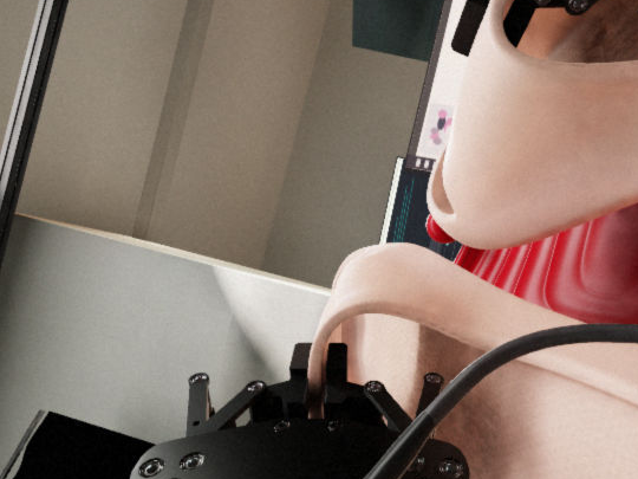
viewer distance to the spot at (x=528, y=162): 13.9 centimetres
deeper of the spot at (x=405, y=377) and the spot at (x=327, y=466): The spot at (x=405, y=377)
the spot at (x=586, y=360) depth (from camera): 10.6 centimetres
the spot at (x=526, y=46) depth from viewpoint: 19.5 centimetres
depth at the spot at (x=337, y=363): 15.6 centimetres
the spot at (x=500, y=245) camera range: 18.9 centimetres
